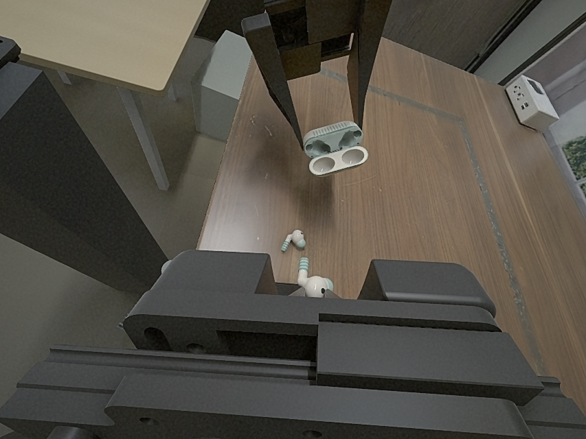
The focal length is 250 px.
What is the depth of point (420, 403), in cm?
2.9
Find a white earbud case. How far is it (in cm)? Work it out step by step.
Position in the image: (326, 141)
Edges: (308, 156), (362, 141)
Apparent span = √((362 - 308)² + (156 - 141)²) = 56 px
True span ≈ 5.7 cm
Distance = focal length × true span / apparent span = 250 × 5.7 / 56 = 25.4 cm
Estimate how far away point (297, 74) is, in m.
0.268
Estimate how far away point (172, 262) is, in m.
0.050
